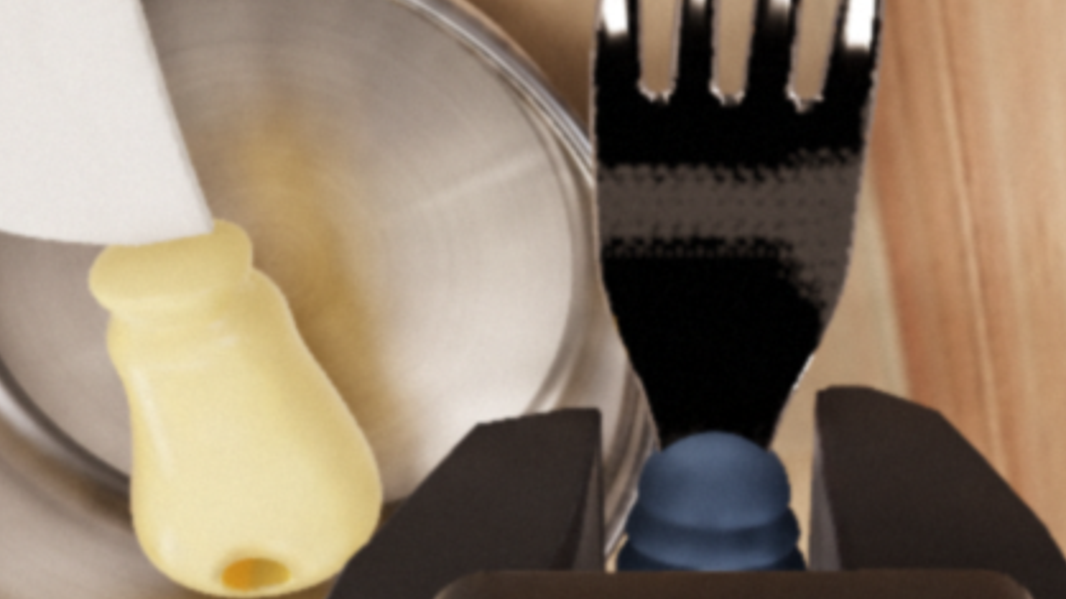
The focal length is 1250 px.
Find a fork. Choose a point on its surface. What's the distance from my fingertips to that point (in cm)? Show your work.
Where the fingertips would meet: at (705, 496), depth ≈ 12.7 cm
Fork: at (735, 319), depth ≈ 11.6 cm
Forward = object depth - fingertip depth = 11.6 - 12.7 = -1.1 cm
Right of the fingertips ≈ 0.3 cm
Down from the fingertips ≈ -1.9 cm
Total distance = √(forward² + right² + down²) = √((-1.1)² + 0.3² + (-1.9)²) = 2.2 cm
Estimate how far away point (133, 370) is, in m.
0.134
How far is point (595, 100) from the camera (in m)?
0.112
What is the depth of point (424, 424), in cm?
16.8
